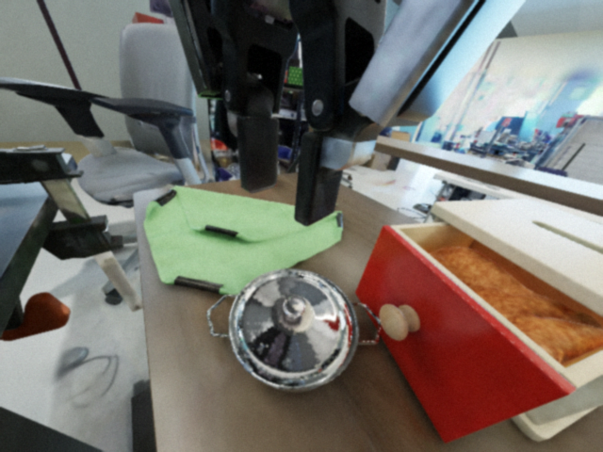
(1) Camera distance of the steel pot lid at 283,320? Report lengths in m.
Solution: 0.148
(2) Is the spot at 406,244 further away from the camera than the grey office chair at 162,99?
Solution: No
(3) I'd like to know the distance between the grey office chair at 162,99 and the steel pot lid at 283,320. Report lengths in m.
Solution: 1.192
(4) I'd like the distance from the camera to the spot at 231,26. Report lengths in m.
Solution: 0.065
